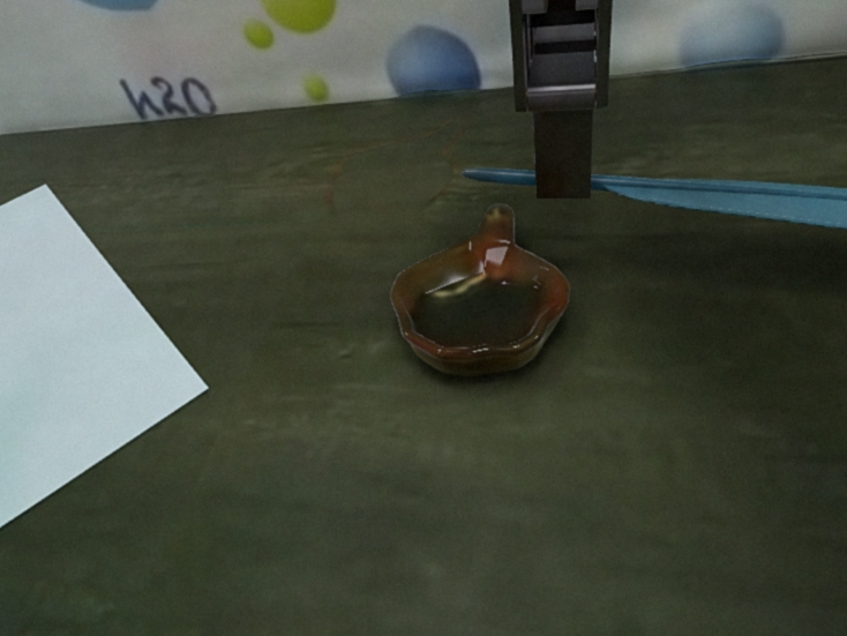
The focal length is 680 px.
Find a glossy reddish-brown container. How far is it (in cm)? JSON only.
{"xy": [447, 292], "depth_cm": 31.8}
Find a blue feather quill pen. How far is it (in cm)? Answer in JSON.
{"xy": [815, 211], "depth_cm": 27.5}
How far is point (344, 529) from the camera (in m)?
0.25
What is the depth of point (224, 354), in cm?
33.7
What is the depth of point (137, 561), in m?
0.26
